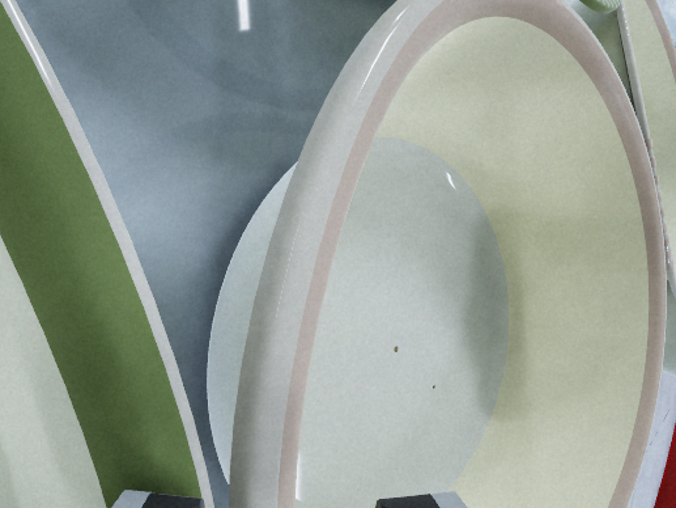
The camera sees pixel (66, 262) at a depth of 6.9 cm.
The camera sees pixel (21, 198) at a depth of 6.5 cm.
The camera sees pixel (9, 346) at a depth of 8.4 cm.
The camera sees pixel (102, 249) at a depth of 7.1 cm.
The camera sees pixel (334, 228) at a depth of 9.8 cm.
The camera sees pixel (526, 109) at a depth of 27.2 cm.
